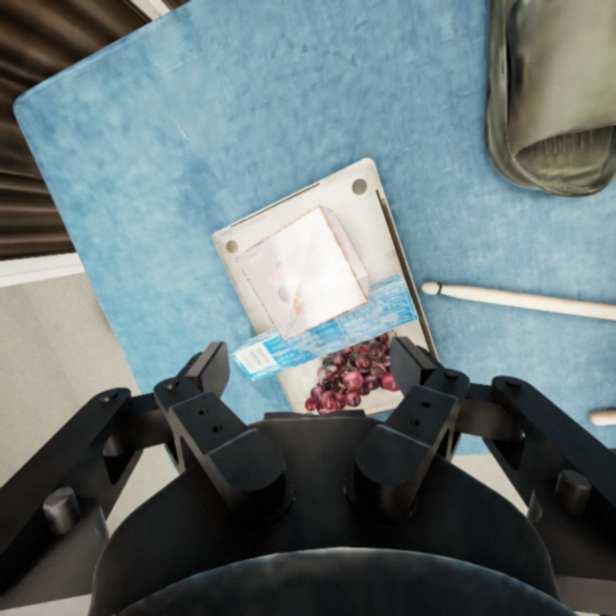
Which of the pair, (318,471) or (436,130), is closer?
(318,471)

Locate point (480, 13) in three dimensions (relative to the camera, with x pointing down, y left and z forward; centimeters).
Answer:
(-26.2, -15.4, 24.9)

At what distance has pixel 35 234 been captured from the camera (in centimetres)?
44.2

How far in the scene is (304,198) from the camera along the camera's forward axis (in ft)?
1.02

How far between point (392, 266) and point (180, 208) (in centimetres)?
27.1

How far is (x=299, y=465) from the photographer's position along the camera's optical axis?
0.07m

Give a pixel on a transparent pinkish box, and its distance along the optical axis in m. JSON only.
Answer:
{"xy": [324, 266], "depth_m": 0.216}

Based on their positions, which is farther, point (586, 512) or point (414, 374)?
point (414, 374)

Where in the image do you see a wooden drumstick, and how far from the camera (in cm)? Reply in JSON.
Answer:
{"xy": [604, 309], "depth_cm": 28.4}

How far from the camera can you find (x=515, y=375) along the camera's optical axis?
1.096 ft

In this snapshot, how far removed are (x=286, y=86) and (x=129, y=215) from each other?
25.2cm

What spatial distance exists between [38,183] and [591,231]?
71.2cm

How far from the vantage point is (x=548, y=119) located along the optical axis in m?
0.23

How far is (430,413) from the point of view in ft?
0.24

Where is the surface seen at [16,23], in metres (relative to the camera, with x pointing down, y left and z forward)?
(-0.342, 0.350, 0.335)

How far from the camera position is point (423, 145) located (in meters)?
0.28

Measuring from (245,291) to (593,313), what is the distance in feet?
1.25

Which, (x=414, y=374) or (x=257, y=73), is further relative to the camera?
(x=257, y=73)

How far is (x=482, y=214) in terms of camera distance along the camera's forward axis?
293 millimetres
